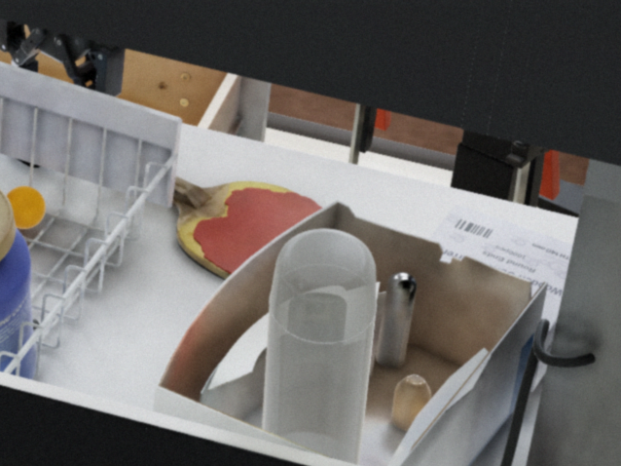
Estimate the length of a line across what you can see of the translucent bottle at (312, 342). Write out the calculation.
Actual size: about 8.3 cm
Opposite edges: (267, 338), (371, 349)
Size in pixels = sqrt((371 - 267)^2 + (349 - 338)^2) = 105 px
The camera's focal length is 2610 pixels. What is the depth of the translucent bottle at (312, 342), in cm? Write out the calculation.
Depth = focal length * actual size / size in pixels = 2610 * 8.3 / 105 = 206.3 cm
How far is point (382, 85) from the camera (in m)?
1.771
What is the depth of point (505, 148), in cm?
298.7
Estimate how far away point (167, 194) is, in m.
2.417
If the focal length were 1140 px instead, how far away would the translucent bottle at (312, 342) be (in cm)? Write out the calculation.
Depth = focal length * actual size / size in pixels = 1140 * 8.3 / 105 = 90.1 cm
